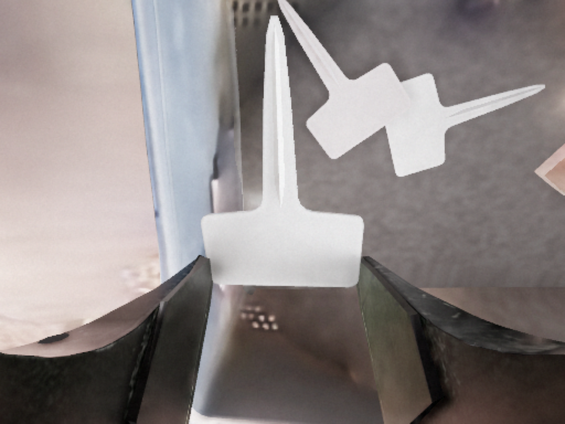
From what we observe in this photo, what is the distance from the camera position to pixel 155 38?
0.152 meters

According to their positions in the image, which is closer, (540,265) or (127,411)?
(127,411)

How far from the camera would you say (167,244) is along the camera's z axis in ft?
0.607

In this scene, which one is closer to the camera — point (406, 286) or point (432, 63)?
point (406, 286)

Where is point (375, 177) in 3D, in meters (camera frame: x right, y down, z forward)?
(0.067, -0.025, 0.249)

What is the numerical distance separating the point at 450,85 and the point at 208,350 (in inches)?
9.31

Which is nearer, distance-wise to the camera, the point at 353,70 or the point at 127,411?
the point at 127,411

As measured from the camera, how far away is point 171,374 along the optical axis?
3.79 inches

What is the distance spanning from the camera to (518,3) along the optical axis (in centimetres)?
19.8

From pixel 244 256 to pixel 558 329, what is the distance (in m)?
0.261

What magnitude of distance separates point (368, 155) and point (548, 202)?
0.140 meters

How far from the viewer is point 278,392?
233 mm

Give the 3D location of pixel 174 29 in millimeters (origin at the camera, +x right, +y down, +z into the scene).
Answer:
(-50, -85, 160)

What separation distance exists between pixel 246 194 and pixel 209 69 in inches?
3.76

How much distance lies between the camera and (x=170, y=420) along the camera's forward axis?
0.096 meters

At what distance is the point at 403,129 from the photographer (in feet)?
0.757

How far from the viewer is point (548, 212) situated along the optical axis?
257mm
